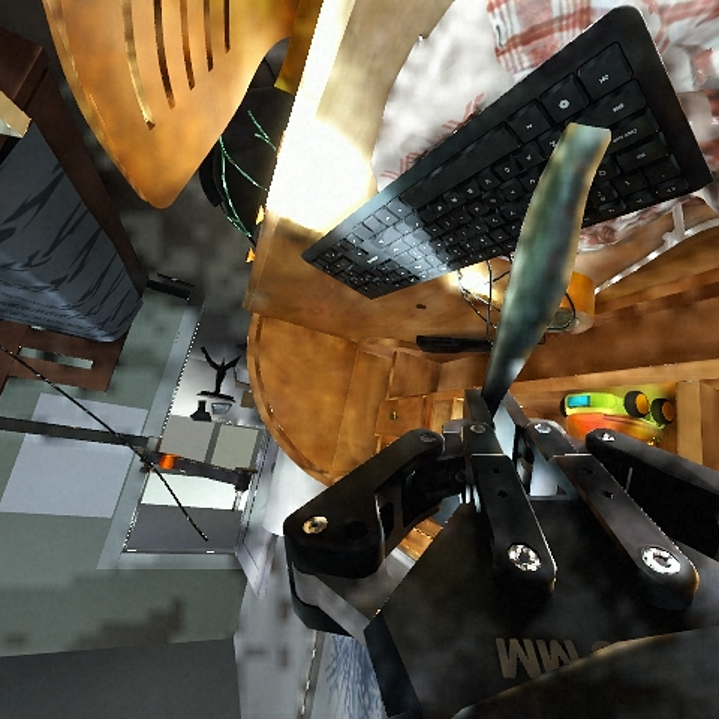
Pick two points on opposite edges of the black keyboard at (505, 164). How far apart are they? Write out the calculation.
Physical size ≈ 41.3 cm
Edges: (301, 254), (675, 90)
Size in pixels = √((675 - 301)² + (254 - 90)²) = 408 px
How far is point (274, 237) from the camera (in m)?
0.494
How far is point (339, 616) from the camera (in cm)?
7.6
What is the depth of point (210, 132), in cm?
44.7
